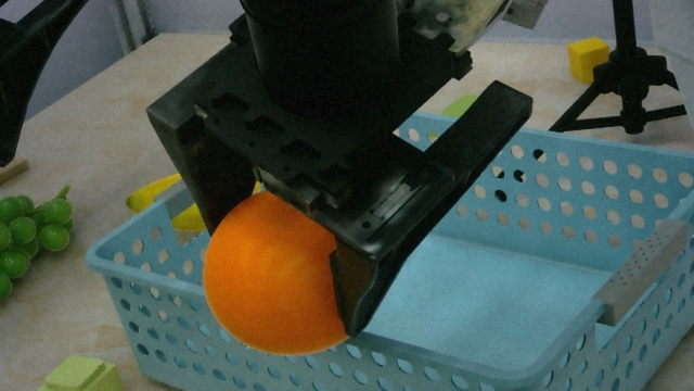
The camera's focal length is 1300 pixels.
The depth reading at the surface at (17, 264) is 88.3cm.
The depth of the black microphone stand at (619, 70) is 86.3cm.
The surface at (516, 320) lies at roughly 73.3cm from the camera.
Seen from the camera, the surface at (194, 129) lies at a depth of 54.8cm.
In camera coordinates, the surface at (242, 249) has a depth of 55.0cm.
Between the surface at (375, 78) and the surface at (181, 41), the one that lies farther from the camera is the surface at (181, 41).
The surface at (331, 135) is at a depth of 49.6cm.
